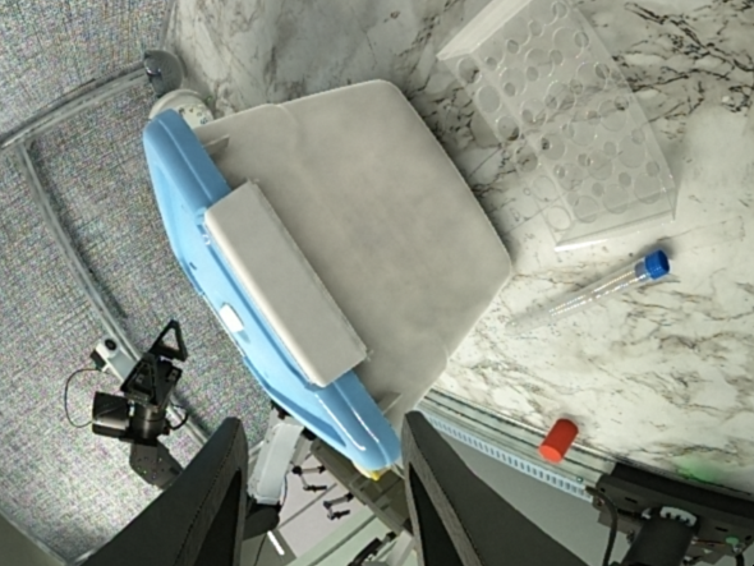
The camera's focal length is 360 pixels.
For the jaws to point directly at the clear test tube rack at (x=630, y=197), the camera frame direction is up.
Centering the claw on the red cylinder means moving it 23 centimetres right and 19 centimetres down.
Relative to my fingers, the clear test tube rack at (x=630, y=197) is on my right.
